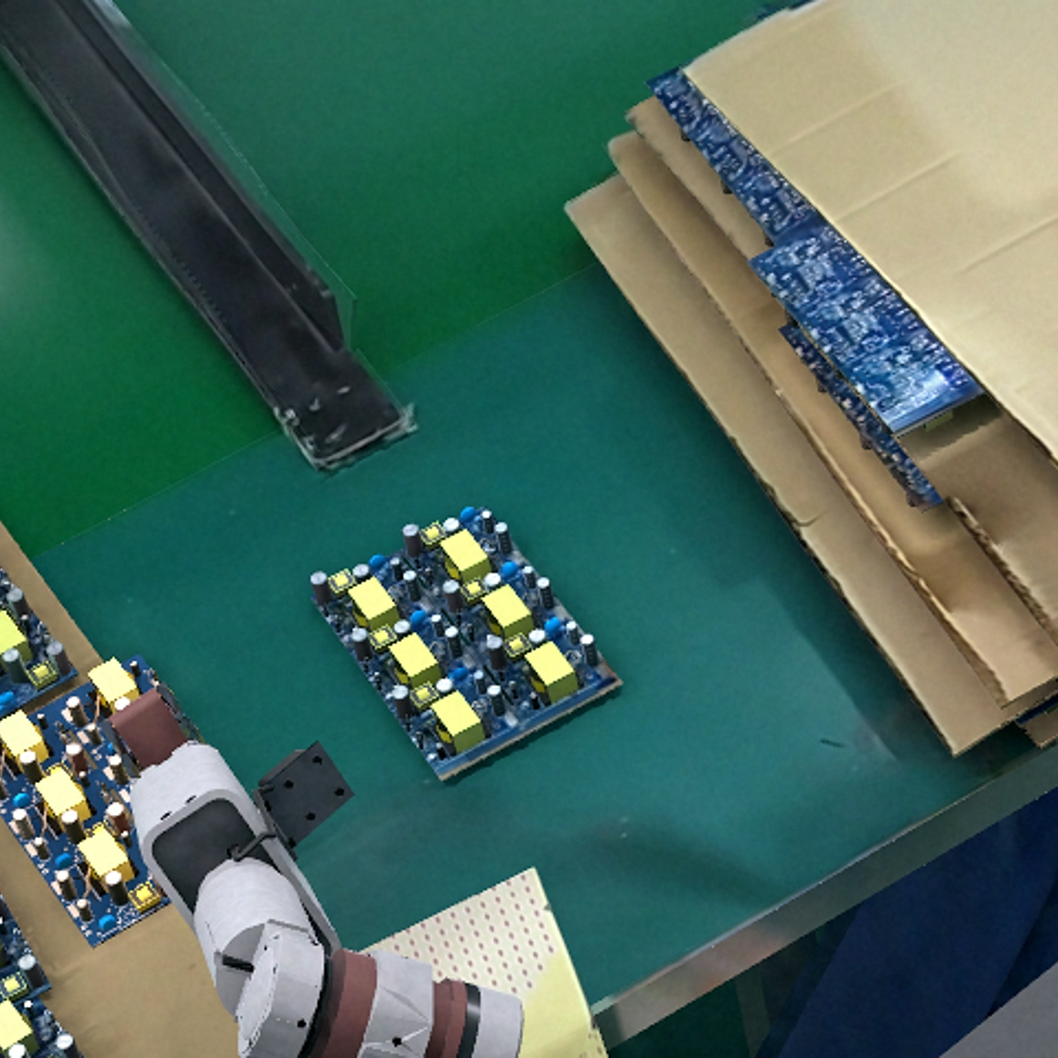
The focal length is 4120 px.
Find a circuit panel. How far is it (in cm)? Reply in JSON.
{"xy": [444, 730], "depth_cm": 187.5}
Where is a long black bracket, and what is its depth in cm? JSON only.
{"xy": [239, 287], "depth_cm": 208.2}
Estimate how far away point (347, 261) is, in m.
2.096
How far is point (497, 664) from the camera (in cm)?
190.6
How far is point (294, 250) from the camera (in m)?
2.036
